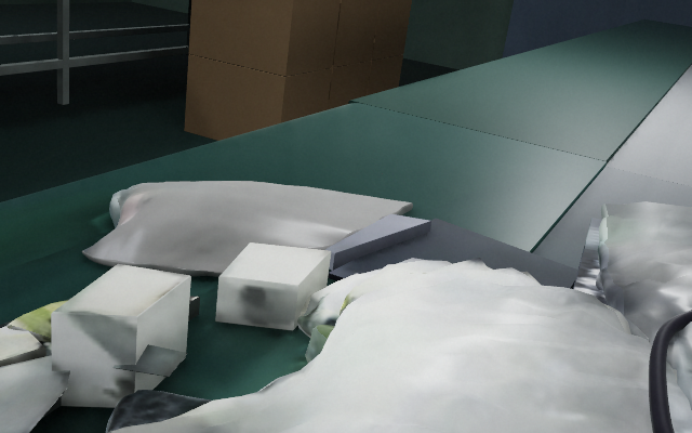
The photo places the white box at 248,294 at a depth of 45.8 centimeters.
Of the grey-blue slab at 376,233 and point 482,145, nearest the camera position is the grey-blue slab at 376,233.
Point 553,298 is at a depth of 38.9 centimeters.
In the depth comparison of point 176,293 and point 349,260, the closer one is point 176,293.
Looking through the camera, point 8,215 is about 57.4 centimeters away.
